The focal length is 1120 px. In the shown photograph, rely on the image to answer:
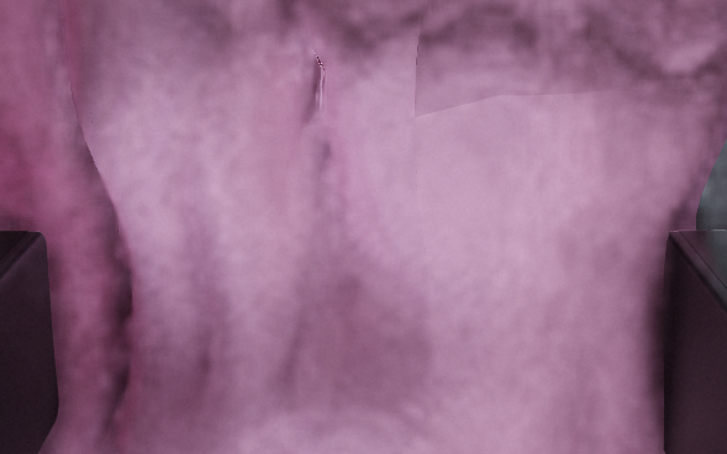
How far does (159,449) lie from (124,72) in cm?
3.8

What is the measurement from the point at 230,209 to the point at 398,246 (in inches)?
0.61

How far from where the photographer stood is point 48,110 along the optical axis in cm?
12.0

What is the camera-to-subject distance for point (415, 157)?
0.300 ft

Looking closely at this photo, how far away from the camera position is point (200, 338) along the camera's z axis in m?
0.11

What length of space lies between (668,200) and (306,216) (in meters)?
0.03

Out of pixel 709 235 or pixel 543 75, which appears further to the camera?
pixel 709 235

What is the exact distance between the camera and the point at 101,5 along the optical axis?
0.10 meters

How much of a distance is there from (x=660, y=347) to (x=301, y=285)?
3.9 centimetres

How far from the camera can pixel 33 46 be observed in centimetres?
11.5

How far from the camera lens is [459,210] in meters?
0.09

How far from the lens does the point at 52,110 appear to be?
120mm

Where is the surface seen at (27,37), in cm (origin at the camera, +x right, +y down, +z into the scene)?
(-3.4, -1.9, 11.4)

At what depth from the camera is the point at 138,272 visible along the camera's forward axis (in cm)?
11.5

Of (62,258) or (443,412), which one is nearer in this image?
(443,412)

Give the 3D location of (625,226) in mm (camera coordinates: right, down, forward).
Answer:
(24, 0, 102)

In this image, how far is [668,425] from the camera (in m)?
0.11

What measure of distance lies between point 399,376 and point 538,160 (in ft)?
0.08

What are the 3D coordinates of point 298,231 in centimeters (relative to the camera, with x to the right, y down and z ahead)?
(-0.6, 0.0, 10.2)

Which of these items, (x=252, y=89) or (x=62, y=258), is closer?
(x=252, y=89)

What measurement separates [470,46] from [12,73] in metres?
0.05
